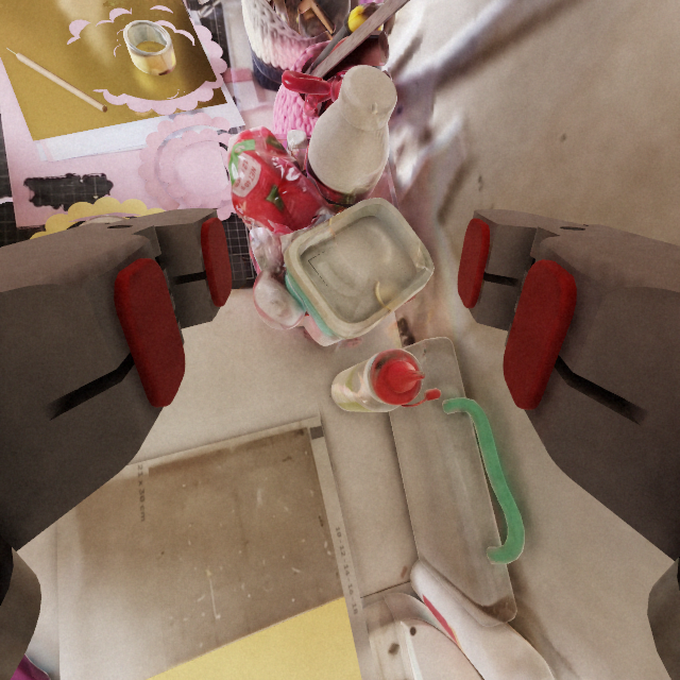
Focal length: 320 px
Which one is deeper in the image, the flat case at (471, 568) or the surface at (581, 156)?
the flat case at (471, 568)
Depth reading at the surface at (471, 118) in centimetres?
23.9 cm
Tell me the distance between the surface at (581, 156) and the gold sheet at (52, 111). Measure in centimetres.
50.5 cm
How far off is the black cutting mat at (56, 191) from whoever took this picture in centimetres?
34.1 cm
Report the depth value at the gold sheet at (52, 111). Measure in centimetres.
35.2 cm
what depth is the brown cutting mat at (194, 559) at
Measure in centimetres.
29.1 cm
